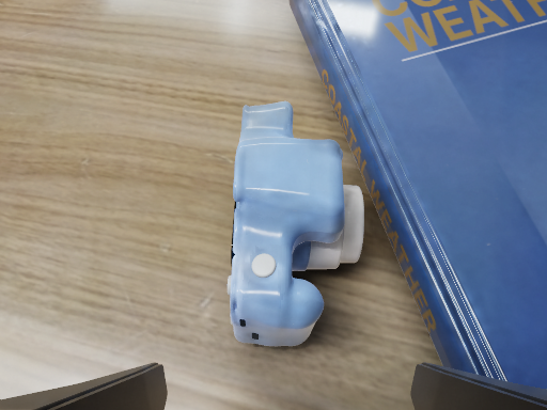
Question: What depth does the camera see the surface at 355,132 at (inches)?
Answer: 8.0 inches

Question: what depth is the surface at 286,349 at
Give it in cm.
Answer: 18.5 centimeters

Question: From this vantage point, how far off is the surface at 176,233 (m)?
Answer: 0.209 meters

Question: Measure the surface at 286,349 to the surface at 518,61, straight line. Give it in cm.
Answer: 15.8 centimeters

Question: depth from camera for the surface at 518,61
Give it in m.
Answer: 0.209 meters

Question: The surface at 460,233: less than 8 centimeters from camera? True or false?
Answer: false

